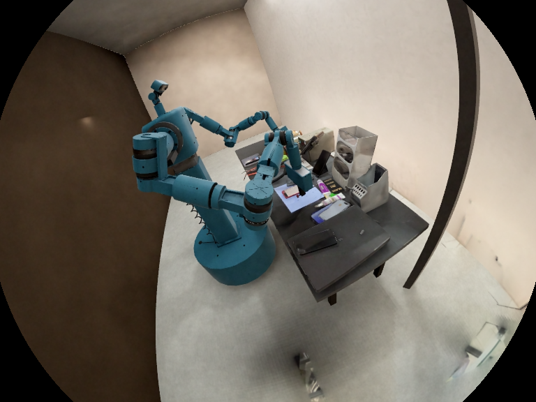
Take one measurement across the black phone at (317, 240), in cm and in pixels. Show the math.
True size ≈ 14.9 cm
Endpoints: (296, 248), (334, 235)
Size in the image = √((334 - 296)² + (248 - 235)²) = 40 px
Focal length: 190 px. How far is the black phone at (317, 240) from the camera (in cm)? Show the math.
Depth = focal length · true size / size in the image = 190 · 14.9 / 40 = 70.8 cm
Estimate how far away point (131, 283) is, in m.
1.123
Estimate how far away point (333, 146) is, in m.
1.258
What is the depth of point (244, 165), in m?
1.491
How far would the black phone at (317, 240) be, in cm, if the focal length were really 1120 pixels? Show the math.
Depth = focal length · true size / size in the image = 1120 · 14.9 / 40 = 417.2 cm
